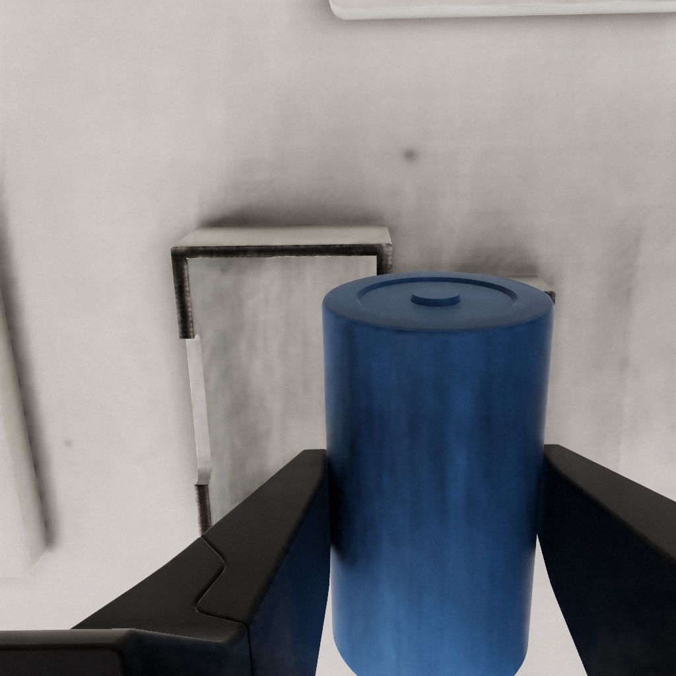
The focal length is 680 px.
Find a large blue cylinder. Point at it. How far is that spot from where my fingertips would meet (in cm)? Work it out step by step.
Where the fingertips would meet: at (417, 478), depth: about 11.0 cm
Large blue cylinder: at (469, 448), depth: about 8.6 cm
Forward = object depth - fingertip depth = 8.6 - 11.0 = -2.4 cm
Right of the fingertips: about 0.4 cm
Down from the fingertips: about -0.9 cm
Total distance = sqrt(forward^2 + right^2 + down^2) = sqrt((-2.4)^2 + 0.4^2 + (-0.9)^2) = 2.6 cm
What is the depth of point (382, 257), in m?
0.121
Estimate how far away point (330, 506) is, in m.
0.103
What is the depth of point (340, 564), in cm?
10.2
